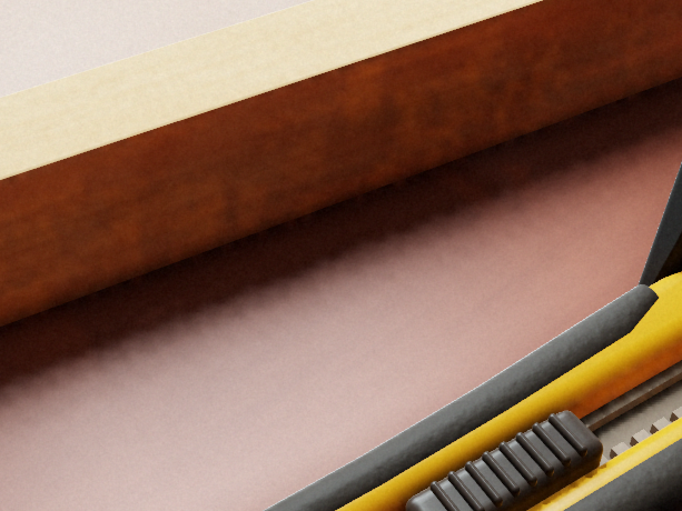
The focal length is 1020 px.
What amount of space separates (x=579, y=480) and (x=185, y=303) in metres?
0.092

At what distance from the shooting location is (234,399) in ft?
0.665

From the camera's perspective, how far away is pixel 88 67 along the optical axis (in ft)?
1.031

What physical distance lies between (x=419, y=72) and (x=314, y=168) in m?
0.031

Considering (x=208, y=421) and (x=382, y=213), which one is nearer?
(x=208, y=421)

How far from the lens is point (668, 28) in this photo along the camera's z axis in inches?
9.99

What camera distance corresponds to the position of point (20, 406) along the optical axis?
20.3 centimetres

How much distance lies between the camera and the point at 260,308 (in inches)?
8.63

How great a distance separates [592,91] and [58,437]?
151mm

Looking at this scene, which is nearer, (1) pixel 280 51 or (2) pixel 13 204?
(2) pixel 13 204

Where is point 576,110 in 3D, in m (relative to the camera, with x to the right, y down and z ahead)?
(0.059, -0.036, 0.258)

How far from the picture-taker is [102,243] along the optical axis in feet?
0.705

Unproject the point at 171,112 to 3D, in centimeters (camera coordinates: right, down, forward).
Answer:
(-3.4, -2.9, 20.5)

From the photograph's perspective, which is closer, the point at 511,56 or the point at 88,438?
the point at 88,438

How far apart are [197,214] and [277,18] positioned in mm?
48

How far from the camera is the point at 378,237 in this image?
23.3cm

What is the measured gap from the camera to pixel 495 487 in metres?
0.164
